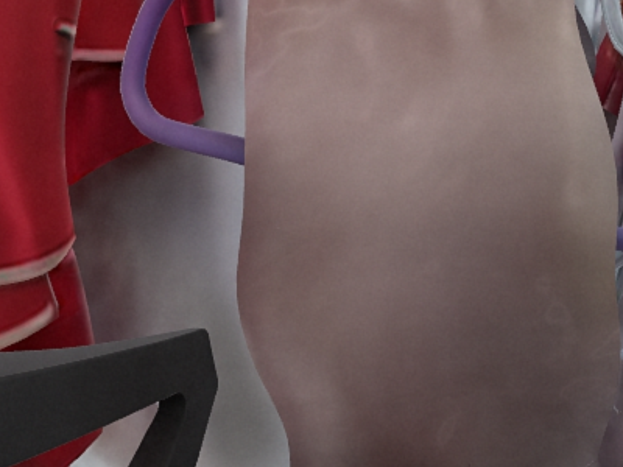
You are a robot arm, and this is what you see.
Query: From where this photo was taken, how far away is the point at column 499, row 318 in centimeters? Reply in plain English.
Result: Its depth is about 5.9 cm.
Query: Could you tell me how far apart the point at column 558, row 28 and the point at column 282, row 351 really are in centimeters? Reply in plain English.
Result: Looks like 7.2 cm.
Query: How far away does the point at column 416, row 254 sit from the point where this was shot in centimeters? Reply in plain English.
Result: Looks like 6.4 cm.
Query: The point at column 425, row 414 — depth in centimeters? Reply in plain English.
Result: 6.6 cm from the camera.
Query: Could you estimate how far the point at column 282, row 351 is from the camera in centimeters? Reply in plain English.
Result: 7.9 cm.
